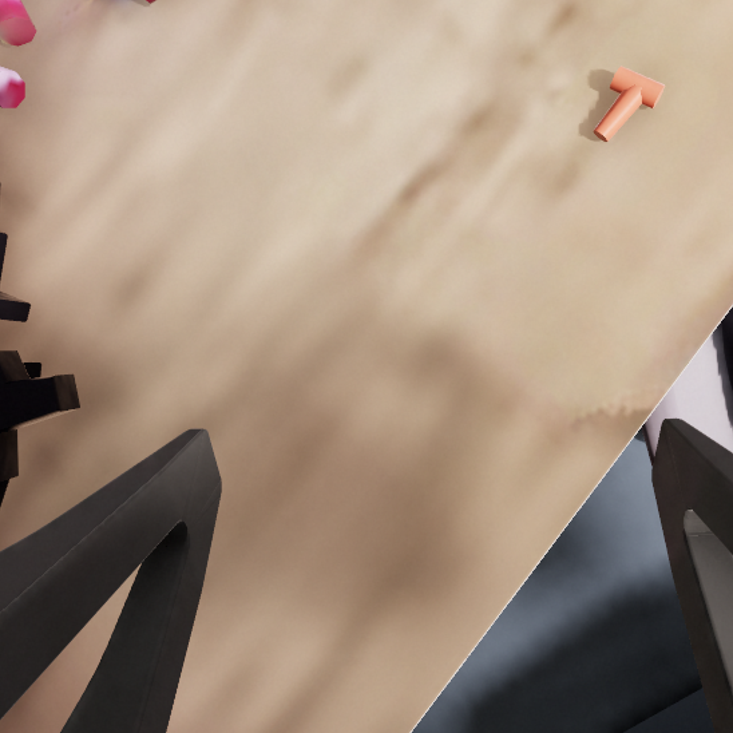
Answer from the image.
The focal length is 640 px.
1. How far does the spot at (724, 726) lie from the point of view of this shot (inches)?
3.4in.
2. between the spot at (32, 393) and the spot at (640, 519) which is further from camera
The spot at (640, 519).
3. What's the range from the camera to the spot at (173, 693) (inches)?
4.1in.
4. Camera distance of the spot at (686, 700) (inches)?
29.5in.
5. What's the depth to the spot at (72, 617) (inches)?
3.1in.
